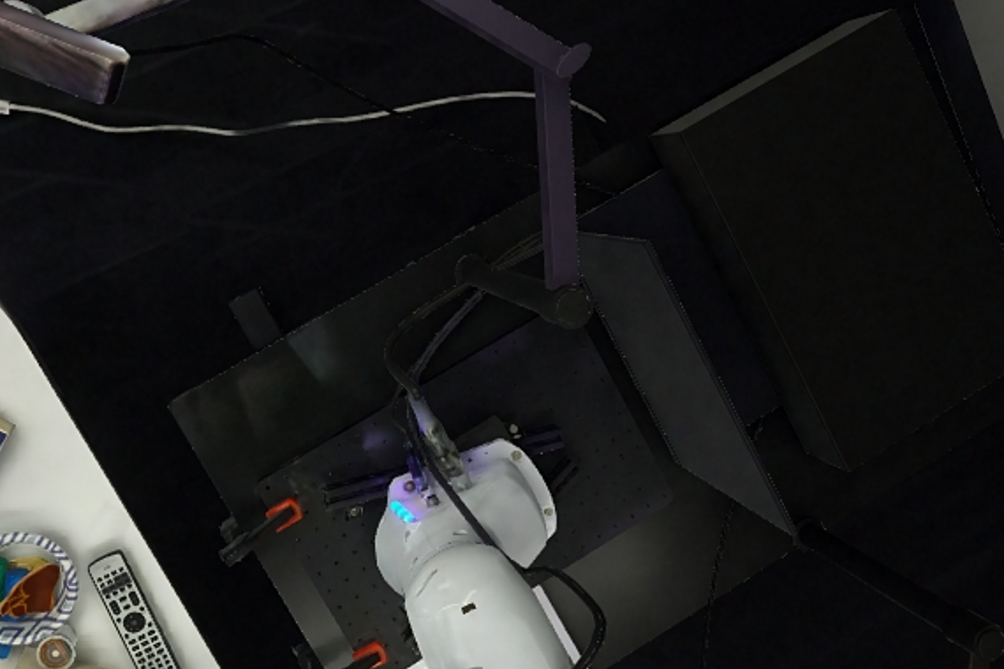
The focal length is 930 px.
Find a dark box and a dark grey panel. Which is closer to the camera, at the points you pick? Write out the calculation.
Dark box: pixel (853, 236), depth ~ 113.9 cm
Dark grey panel: pixel (633, 259), depth ~ 96.7 cm
Depths: 96.7 < 113.9
Closer to the camera: dark grey panel
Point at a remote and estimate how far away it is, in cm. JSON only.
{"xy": [125, 587], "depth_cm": 125.4}
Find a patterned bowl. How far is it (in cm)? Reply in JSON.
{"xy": [64, 594], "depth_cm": 124.2}
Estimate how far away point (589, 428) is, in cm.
118.8
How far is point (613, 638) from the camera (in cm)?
122.5
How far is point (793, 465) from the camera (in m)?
1.25
